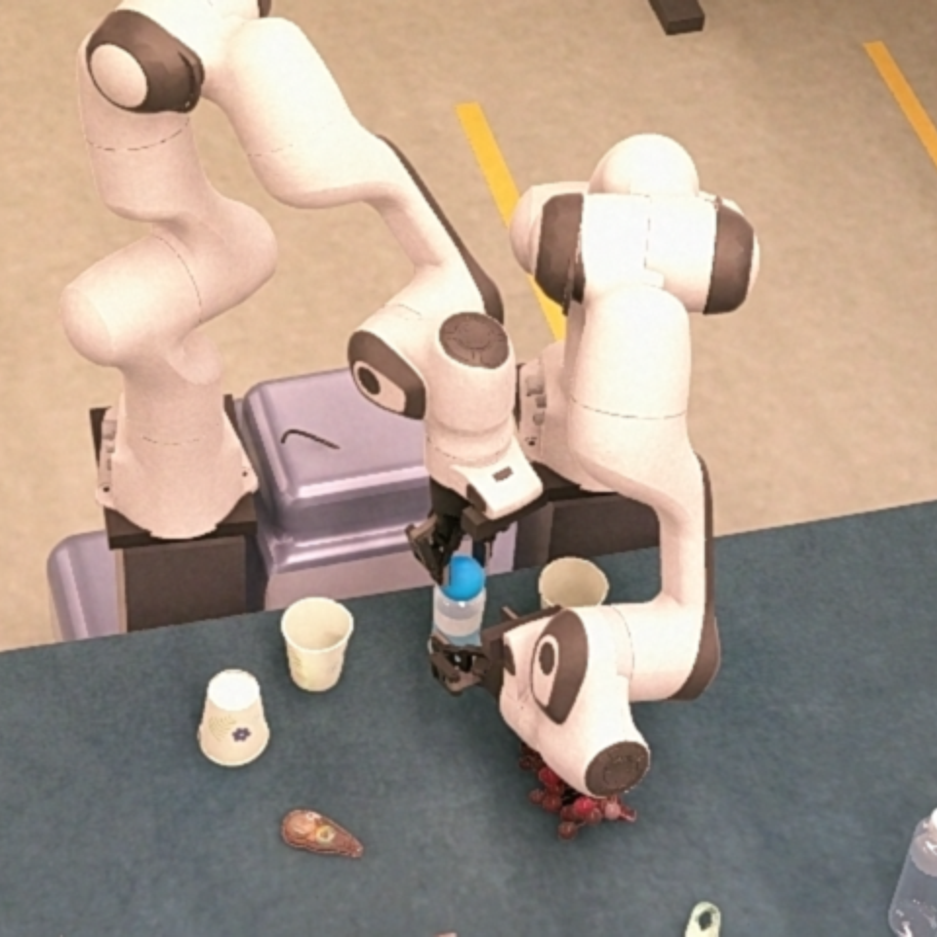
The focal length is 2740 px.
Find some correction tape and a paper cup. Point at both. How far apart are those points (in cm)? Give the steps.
Correction tape: pixel (319, 832), depth: about 283.3 cm
Paper cup: pixel (237, 715), depth: about 286.3 cm
Difference across the image: about 14.6 cm
Depth difference = 286.3 - 283.3 = 3.0 cm
Distance = sqrt(difference across the image^2 + depth difference^2) = sqrt(14.6^2 + 3.0^2) = 14.9 cm
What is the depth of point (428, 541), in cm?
282.1
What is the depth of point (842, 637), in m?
3.032
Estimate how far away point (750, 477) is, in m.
4.217
